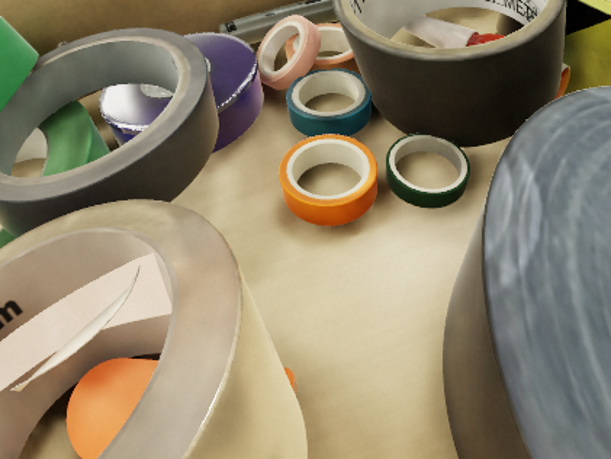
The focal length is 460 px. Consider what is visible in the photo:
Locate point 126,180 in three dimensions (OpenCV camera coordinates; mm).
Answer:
(-50, -15, 124)

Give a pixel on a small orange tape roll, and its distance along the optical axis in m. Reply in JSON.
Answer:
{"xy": [349, 204], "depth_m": 0.151}

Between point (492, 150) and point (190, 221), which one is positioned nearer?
point (190, 221)

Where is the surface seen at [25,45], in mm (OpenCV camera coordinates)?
(-108, -76, 150)

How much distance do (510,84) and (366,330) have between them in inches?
3.68

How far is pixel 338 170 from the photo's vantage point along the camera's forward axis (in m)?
0.174

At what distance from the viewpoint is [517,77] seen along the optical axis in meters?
0.138

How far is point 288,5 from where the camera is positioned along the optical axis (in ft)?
0.743

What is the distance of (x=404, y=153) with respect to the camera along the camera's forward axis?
0.173 metres

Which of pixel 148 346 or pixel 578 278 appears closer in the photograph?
pixel 578 278

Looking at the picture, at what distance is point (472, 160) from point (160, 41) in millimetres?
128

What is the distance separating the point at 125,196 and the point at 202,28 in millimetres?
137

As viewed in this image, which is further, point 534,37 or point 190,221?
point 534,37

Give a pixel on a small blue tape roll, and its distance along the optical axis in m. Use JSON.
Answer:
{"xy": [309, 87], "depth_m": 0.194}

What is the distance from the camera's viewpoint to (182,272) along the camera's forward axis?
0.080 meters

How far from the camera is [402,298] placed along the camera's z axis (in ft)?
0.464

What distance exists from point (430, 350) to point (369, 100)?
0.328 feet

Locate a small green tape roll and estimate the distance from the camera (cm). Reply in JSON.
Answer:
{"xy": [423, 141], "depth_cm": 17.1}

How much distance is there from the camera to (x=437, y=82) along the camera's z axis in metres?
0.142

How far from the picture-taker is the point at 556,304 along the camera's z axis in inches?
3.33
